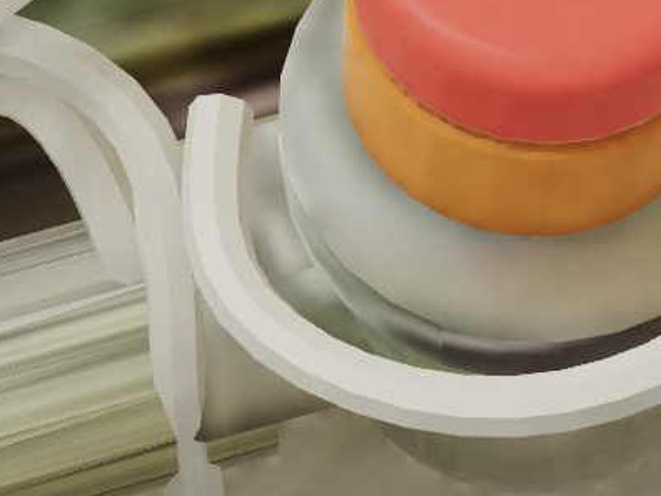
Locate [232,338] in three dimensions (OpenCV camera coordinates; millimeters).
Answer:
(-9, 8, 501)

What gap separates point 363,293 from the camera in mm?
488

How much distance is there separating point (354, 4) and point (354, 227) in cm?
2.1

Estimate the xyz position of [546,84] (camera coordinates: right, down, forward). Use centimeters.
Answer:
(1.9, -1.4, 46.4)

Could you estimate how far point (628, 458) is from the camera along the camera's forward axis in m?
0.52

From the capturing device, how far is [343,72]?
48.9 centimetres

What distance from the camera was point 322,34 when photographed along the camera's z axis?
496 mm

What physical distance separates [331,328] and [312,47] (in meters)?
0.03

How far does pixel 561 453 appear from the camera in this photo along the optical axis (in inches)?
20.18

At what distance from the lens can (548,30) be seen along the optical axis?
465mm

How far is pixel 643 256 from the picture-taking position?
0.48 m

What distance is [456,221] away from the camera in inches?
19.06

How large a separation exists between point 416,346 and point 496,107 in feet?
0.11

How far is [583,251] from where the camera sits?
0.48m

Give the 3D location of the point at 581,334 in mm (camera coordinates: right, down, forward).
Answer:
(23, 8, 483)
